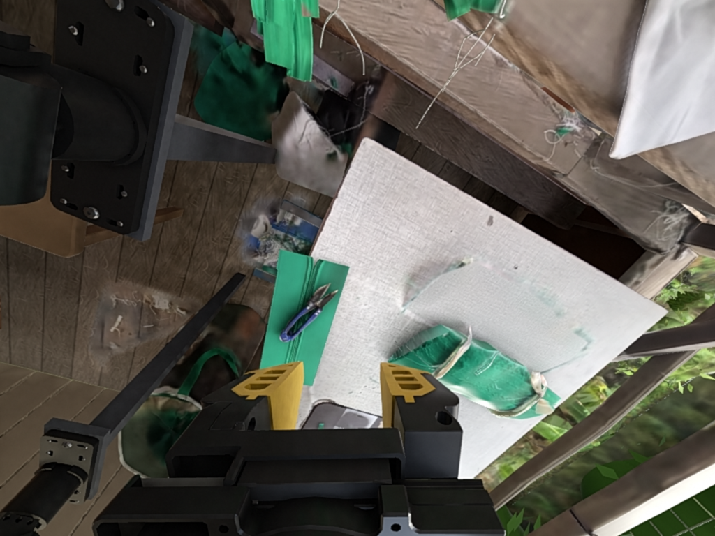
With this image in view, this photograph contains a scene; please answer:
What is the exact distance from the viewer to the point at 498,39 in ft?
0.597

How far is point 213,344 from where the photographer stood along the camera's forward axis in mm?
880

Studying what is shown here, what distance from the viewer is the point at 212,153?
13.65 inches

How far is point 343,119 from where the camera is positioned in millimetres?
617

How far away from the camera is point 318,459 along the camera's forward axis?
0.213ft

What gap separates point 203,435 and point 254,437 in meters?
0.016

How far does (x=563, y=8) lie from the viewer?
159 mm

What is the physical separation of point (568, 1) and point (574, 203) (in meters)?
0.826

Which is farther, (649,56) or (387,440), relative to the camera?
(649,56)

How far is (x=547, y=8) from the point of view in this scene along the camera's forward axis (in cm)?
15.9

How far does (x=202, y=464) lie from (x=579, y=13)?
1.071 feet

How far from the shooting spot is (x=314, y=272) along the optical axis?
0.967 ft

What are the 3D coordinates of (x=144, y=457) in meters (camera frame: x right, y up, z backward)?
(-0.665, -0.593, -0.719)

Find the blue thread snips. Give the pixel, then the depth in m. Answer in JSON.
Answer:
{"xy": [286, 332], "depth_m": 0.315}

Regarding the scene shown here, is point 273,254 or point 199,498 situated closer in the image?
point 199,498

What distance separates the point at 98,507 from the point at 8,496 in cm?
29.9

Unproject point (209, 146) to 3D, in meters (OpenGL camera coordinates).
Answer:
(-0.213, 0.176, -0.332)

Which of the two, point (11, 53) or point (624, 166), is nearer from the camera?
point (11, 53)
